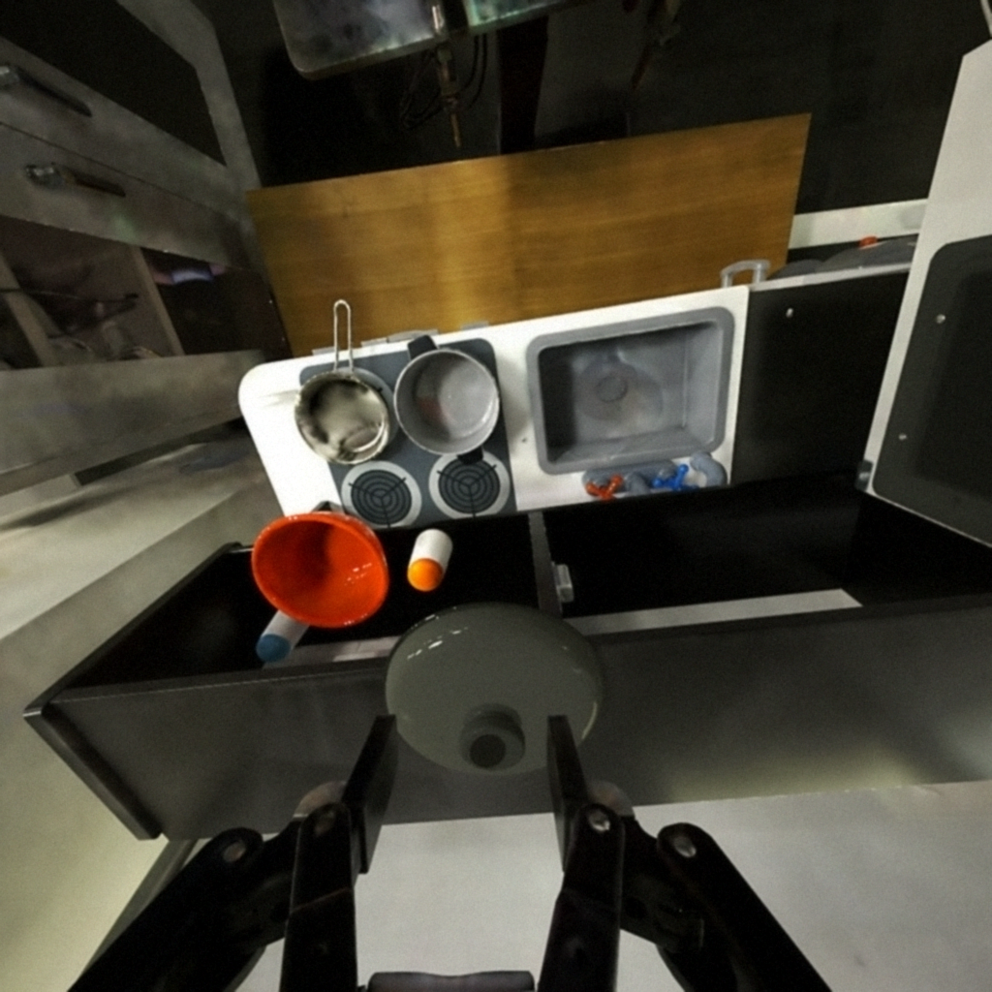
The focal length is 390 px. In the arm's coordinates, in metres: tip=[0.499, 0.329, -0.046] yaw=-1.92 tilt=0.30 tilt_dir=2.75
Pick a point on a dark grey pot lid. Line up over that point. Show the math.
Dark grey pot lid: pixel (524, 668)
Going straight down, the gripper lands at: (478, 648)
Offset right in the picture ≈ 0.021 m
Offset up in the picture ≈ -0.011 m
Picture right, in the arm's axes = (cos(yaw), sin(yaw)) = (cos(-1.92), sin(-1.92)) = (-0.342, -0.940)
Picture up, in the arm's axes = (-sin(yaw), cos(yaw)) = (0.940, -0.342)
Move = offset right * picture right + offset up * picture up = 0.021 * (-0.342, -0.940) + (-0.011) * (0.940, -0.342) = (-0.018, -0.016) m
Goal = tip + move = (0.499, 0.329) + (-0.018, -0.016) = (0.481, 0.313) m
Distance to move = sqrt((-0.018)^2 + (-0.016)^2) = 0.024 m
Lined up to begin with (within 0.02 m)? 0.024 >= 0.02, so no
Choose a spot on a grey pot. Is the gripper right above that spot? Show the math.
Grey pot: pixel (453, 397)
Going straight down, the gripper lands at: (478, 648)
Offset right in the picture ≈ -0.053 m
Offset up in the picture ≈ 0.049 m
Picture right, in the arm's axes = (cos(yaw), sin(yaw)) = (cos(-1.92), sin(-1.92)) = (-0.342, -0.940)
Picture up, in the arm's axes = (-sin(yaw), cos(yaw)) = (0.940, -0.342)
Move = offset right * picture right + offset up * picture up = -0.053 * (-0.342, -0.940) + 0.049 * (0.940, -0.342) = (0.064, 0.033) m
Goal = tip + move = (0.499, 0.329) + (0.064, 0.033) = (0.563, 0.362) m
Distance to move = sqrt(0.064^2 + 0.033^2) = 0.072 m
Lined up (within 0.02 m)? 0.072 >= 0.02, so no
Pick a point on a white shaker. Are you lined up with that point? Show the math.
White shaker: pixel (271, 651)
Going straight down, the gripper lands at: (478, 648)
Offset right in the picture ≈ -0.193 m
Offset up in the picture ≈ -0.129 m
Picture right, in the arm's axes = (cos(yaw), sin(yaw)) = (cos(-1.92), sin(-1.92)) = (-0.342, -0.940)
Picture up, in the arm's axes = (-sin(yaw), cos(yaw)) = (0.940, -0.342)
Move = offset right * picture right + offset up * picture up = -0.193 * (-0.342, -0.940) + (-0.129) * (0.940, -0.342) = (-0.055, 0.226) m
Goal = tip + move = (0.499, 0.329) + (-0.055, 0.226) = (0.444, 0.555) m
Distance to move = sqrt((-0.055)^2 + 0.226^2) = 0.233 m
Lined up (within 0.02 m)? 0.233 >= 0.02, so no
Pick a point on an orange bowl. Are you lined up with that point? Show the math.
Orange bowl: pixel (348, 577)
Going straight down, the gripper lands at: (478, 648)
Offset right in the picture ≈ -0.135 m
Offset up in the picture ≈ -0.084 m, ignoring height (the point only appears above the landing spot because of the viewpoint)
Picture right, in the arm's axes = (cos(yaw), sin(yaw)) = (cos(-1.92), sin(-1.92)) = (-0.342, -0.940)
Picture up, in the arm's axes = (-sin(yaw), cos(yaw)) = (0.940, -0.342)
Move = offset right * picture right + offset up * picture up = -0.135 * (-0.342, -0.940) + (-0.084) * (0.940, -0.342) = (-0.033, 0.156) m
Goal = tip + move = (0.499, 0.329) + (-0.033, 0.156) = (0.466, 0.485) m
Distance to move = sqrt((-0.033)^2 + 0.156^2) = 0.159 m
Lined up (within 0.02 m)? 0.159 >= 0.02, so no
